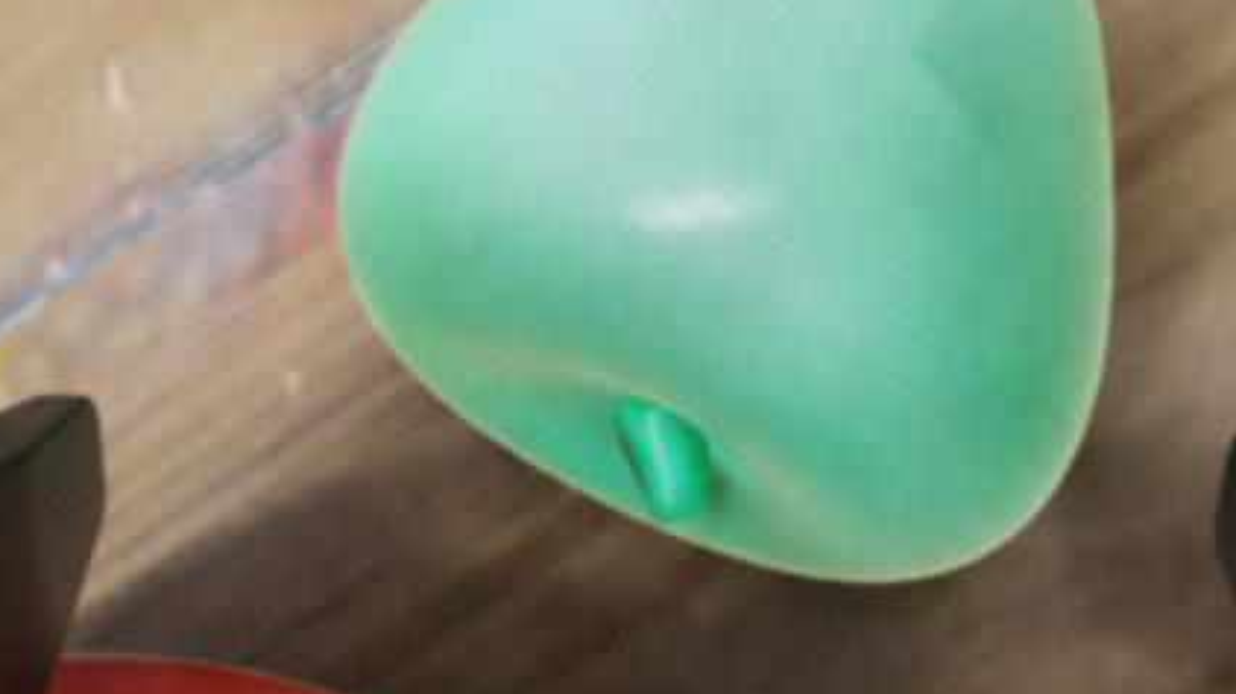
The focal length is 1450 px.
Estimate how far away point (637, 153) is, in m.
0.103
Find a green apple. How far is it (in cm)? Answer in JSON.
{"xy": [666, 244], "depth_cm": 10.2}
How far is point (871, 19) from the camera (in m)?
0.107
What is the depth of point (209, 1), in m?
0.208
